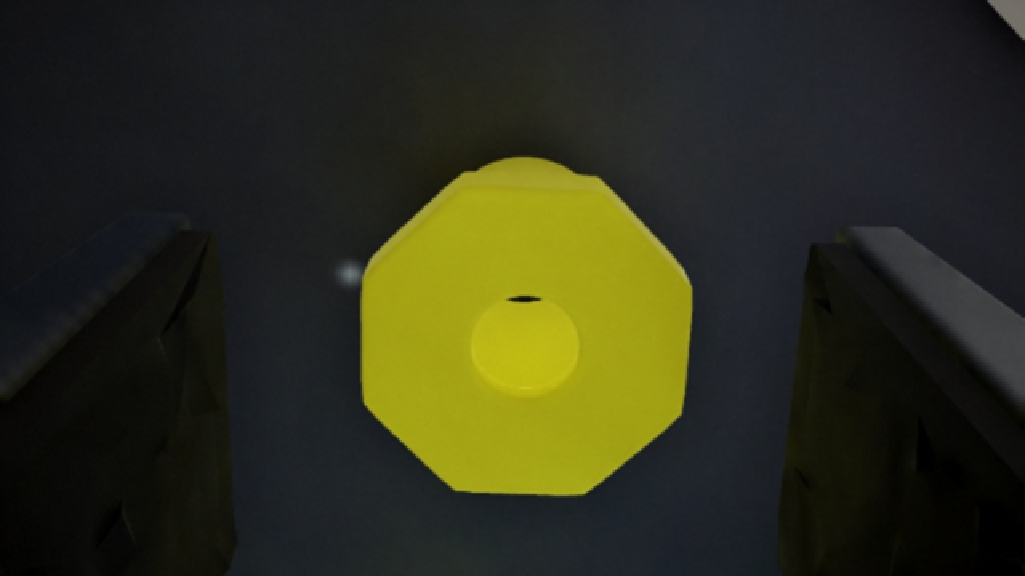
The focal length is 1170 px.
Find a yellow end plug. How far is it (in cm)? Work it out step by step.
Pixel: (510, 424)
Opposite edges: (413, 216), (634, 455)
Size in the image = √((634 − 413)² + (455 − 216)²) = 326 px
Actual size ≈ 2.4 cm
Depth = focal length × actual size ÷ size in the image = 1170 × 2.4 ÷ 326 = 8.6 cm
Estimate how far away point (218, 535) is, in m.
0.076
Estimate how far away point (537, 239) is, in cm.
8.0
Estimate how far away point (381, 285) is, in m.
0.081
